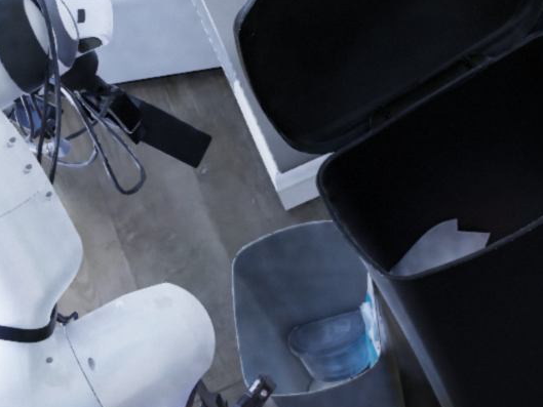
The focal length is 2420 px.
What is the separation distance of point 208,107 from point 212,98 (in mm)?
17

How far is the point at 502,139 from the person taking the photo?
10.624ft

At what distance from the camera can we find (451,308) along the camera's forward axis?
305.5 centimetres

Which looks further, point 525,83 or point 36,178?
point 525,83

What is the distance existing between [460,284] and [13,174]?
0.91m

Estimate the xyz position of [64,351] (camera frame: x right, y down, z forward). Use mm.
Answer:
(-198, 141, 2300)

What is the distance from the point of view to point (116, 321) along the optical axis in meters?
2.31

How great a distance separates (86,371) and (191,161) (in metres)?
0.79

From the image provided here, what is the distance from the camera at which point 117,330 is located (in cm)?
229.9

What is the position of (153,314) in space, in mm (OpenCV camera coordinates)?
(-113, 106, 2302)

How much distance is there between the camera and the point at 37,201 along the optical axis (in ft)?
7.41

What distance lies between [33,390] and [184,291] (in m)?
0.18

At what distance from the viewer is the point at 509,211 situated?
3.34 m

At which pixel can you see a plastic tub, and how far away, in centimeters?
[330,351], 346.6 centimeters

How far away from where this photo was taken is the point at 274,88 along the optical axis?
3074 millimetres

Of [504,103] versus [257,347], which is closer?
[504,103]

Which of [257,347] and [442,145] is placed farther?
[257,347]

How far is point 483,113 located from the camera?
3189 millimetres
